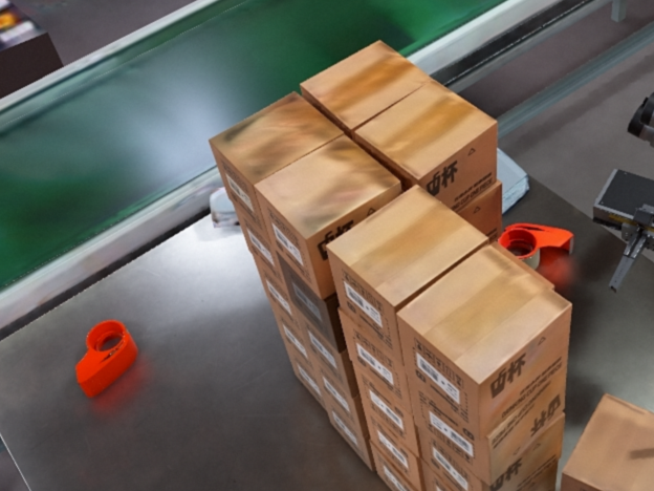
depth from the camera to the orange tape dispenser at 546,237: 1.75 m
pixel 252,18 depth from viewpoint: 2.50 m
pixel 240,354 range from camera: 1.75 m
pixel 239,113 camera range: 2.23 m
